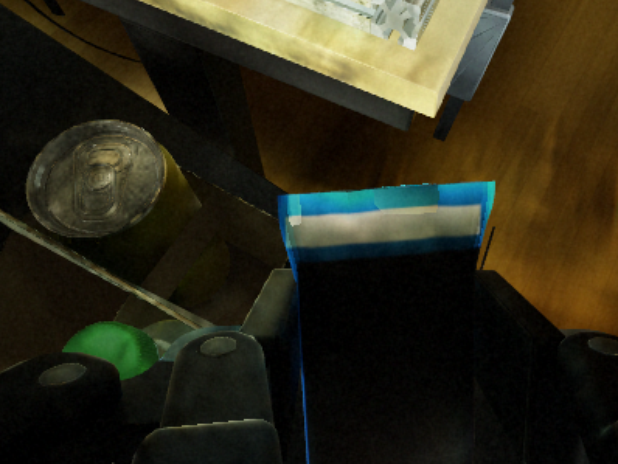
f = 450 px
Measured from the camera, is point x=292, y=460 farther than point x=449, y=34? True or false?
False.
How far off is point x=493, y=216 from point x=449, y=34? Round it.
0.87 m.
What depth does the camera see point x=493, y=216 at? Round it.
1.12 m.
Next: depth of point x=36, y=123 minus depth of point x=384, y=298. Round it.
0.28 m.
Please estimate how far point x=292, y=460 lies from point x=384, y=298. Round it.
0.23 m.
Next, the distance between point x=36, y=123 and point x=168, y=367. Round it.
0.38 m.
